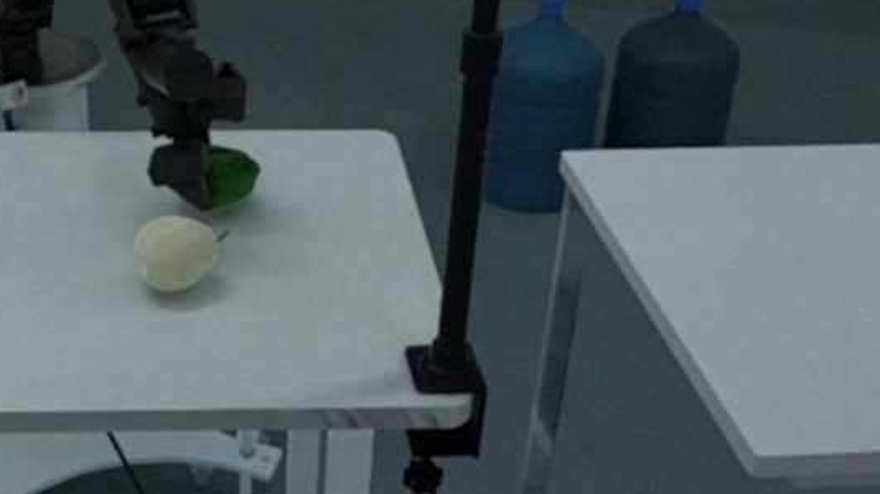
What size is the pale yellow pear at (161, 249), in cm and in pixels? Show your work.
Physical size ≈ 8.0 cm
Endpoints: (135, 241), (210, 265)
Size in pixels = √((210 − 135)² + (265 − 241)²) = 79 px
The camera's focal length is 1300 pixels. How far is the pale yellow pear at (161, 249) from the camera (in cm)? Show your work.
Distance from the camera = focal length × physical size ÷ size in pixels = 1300 × 8.0 ÷ 79 = 131.6 cm
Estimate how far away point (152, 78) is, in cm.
133.6
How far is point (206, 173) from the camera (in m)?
1.440
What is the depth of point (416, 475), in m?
1.281
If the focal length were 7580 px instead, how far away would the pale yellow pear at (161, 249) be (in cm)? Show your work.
Distance from the camera = focal length × physical size ÷ size in pixels = 7580 × 8.0 ÷ 79 = 767.6 cm
